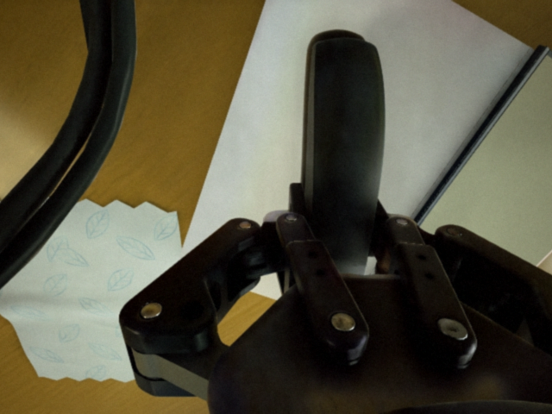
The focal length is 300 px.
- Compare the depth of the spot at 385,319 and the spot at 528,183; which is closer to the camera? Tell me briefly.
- The spot at 385,319, by the look of it.
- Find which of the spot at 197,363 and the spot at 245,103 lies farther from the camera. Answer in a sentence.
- That's the spot at 245,103.
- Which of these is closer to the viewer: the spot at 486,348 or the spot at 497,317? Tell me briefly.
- The spot at 486,348.
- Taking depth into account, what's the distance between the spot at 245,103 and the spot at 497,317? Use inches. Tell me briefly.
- Somewhere around 6.3 in.
